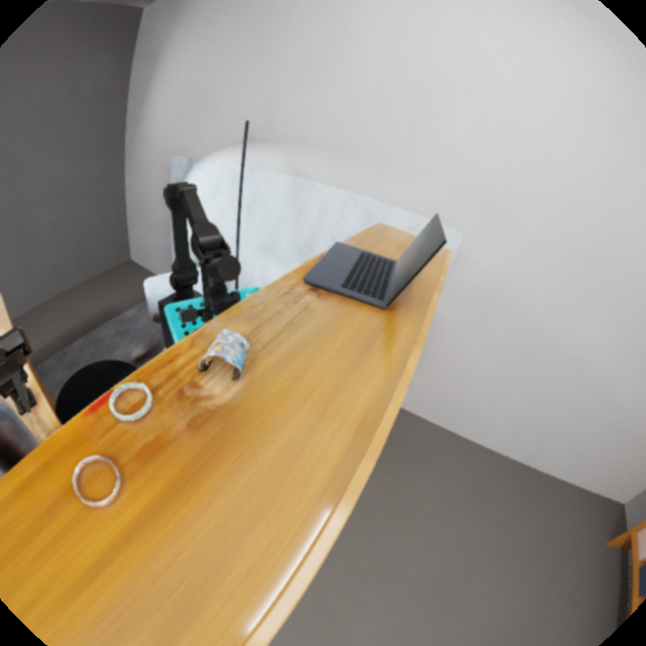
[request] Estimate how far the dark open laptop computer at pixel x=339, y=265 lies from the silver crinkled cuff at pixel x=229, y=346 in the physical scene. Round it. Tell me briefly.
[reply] My estimate is 47 centimetres.
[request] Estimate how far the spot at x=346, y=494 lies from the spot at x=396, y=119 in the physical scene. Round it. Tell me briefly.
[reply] My estimate is 149 centimetres.
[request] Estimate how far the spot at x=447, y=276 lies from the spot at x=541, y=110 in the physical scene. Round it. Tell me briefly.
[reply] My estimate is 99 centimetres.
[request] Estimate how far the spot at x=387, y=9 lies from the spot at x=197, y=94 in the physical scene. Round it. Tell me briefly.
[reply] My estimate is 140 centimetres.
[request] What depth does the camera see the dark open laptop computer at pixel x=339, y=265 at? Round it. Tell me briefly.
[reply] 80 centimetres from the camera.
